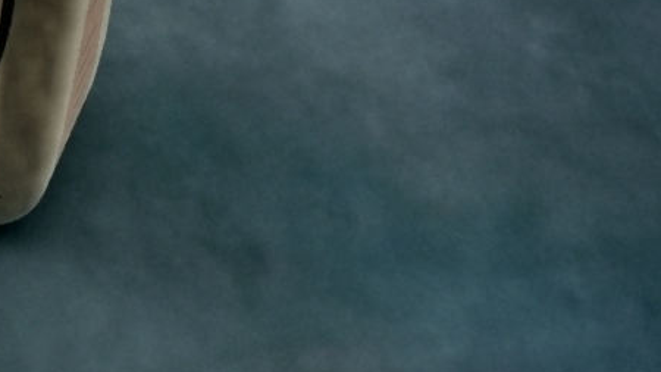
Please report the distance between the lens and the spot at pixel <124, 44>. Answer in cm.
32.4 centimetres or so.
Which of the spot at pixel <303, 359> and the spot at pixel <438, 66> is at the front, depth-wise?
The spot at pixel <303, 359>, it seems.
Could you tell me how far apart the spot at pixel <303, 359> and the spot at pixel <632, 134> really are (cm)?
Looks like 15.5 centimetres.
